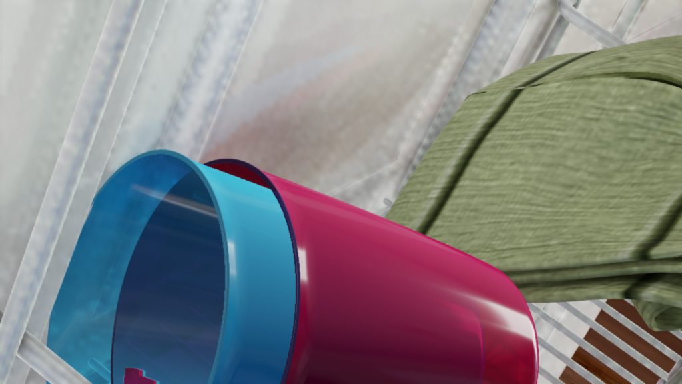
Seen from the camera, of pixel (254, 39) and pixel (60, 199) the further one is pixel (254, 39).
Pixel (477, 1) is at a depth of 50.5 cm.
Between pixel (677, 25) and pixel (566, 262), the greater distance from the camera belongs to pixel (677, 25).
